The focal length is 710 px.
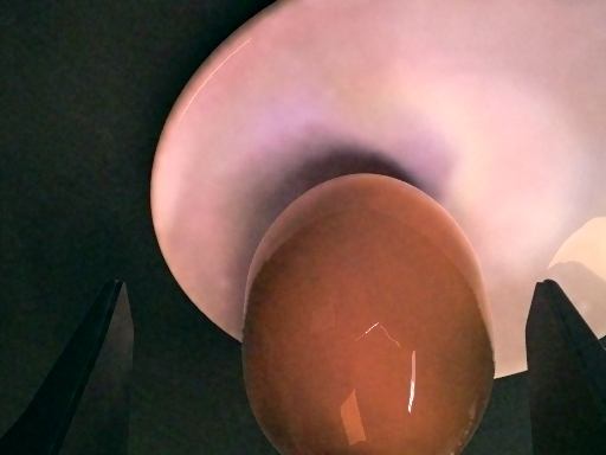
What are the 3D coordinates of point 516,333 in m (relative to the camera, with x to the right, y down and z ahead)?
(0.045, 0.023, 0.151)

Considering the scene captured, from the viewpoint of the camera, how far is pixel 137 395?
183 mm

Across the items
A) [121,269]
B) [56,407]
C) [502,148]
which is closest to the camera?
[56,407]

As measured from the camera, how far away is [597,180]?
0.128 metres

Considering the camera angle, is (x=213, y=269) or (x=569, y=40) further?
(x=213, y=269)

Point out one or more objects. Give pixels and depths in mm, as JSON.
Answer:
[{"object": "round food", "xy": [397, 314], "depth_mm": 100}]

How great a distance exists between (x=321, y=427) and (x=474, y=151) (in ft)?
0.177

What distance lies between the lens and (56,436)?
3.51 inches

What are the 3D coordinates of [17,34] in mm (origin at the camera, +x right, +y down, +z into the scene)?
(-45, -31, 113)

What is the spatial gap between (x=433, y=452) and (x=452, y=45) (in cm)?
6.3

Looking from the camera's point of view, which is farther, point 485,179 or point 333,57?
point 485,179

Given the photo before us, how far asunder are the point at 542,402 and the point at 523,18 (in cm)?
5.9

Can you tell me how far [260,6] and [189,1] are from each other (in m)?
0.011

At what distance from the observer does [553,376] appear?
0.352 ft

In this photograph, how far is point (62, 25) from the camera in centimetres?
11.2

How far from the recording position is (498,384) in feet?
0.591

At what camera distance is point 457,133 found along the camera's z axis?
0.122 m

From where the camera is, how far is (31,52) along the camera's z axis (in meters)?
0.115
